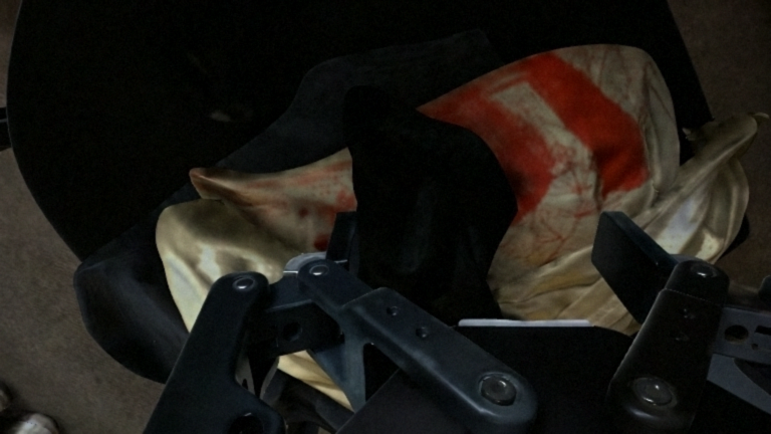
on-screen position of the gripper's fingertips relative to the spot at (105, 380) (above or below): Above.
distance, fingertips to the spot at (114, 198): 25.8 cm.
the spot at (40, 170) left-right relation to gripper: Left.
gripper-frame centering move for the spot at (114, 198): 22.4 cm to the left and 4.2 cm down.
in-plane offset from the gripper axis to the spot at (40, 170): 27.2 cm to the left and 2.2 cm down.
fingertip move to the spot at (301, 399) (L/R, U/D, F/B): 8.3 cm to the left, 13.3 cm down and 3.0 cm forward.
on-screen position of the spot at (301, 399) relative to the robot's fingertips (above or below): Below.
